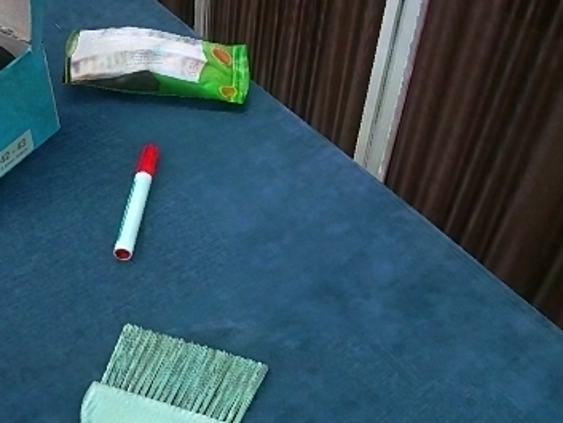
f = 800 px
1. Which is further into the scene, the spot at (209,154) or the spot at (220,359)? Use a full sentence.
Depth comparison of the spot at (209,154) and the spot at (220,359): the farther is the spot at (209,154).
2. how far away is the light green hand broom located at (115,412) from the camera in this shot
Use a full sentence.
The depth at the light green hand broom located at (115,412) is 601 millimeters.
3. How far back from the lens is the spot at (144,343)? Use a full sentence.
The distance from the camera to the spot at (144,343) is 646 millimeters.
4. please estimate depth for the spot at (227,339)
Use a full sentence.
Judging by eye, the spot at (227,339) is 664 millimeters from the camera.
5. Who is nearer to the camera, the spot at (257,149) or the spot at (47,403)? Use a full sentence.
Measured from the camera, the closer of the spot at (257,149) and the spot at (47,403) is the spot at (47,403).
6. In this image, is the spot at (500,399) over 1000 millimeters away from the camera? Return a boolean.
False
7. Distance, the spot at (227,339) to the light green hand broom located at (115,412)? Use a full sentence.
The 3D distance between the spot at (227,339) and the light green hand broom located at (115,412) comes to 108 millimeters.
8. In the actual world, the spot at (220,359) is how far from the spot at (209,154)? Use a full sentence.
Between the spot at (220,359) and the spot at (209,154), the distance is 255 millimeters.
